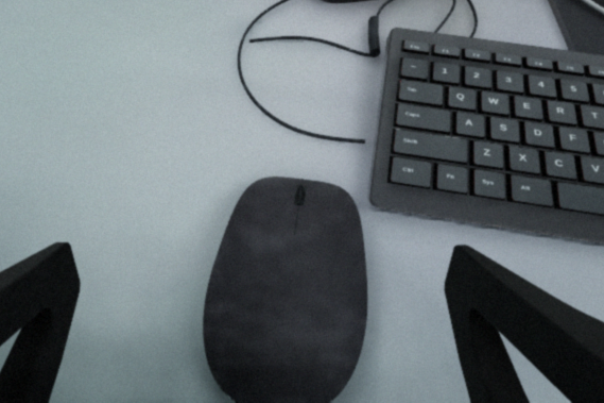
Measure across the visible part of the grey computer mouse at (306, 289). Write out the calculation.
Actual size ≈ 6.4 cm
Opposite edges: (206, 289), (367, 289)
Apparent size = 367 - 206 = 161 px
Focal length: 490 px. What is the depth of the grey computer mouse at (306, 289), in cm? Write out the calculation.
Depth = focal length · actual size / apparent size = 490 · 6.4 / 161 = 19.5 cm
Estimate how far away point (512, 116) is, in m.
0.274
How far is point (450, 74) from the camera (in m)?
0.287
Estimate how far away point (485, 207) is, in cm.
24.2
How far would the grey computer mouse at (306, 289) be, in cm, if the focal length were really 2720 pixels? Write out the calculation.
Depth = focal length · actual size / apparent size = 2720 · 6.4 / 161 = 108.1 cm
